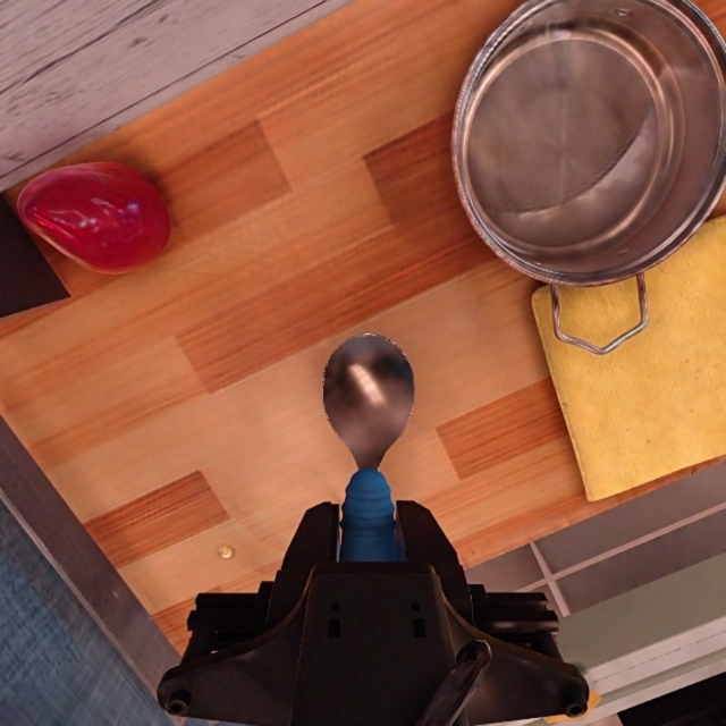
From the current fingertip position, the silver metal pot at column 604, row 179 is reached by moving 9.4 cm to the right, 12.2 cm up and 5.8 cm forward.
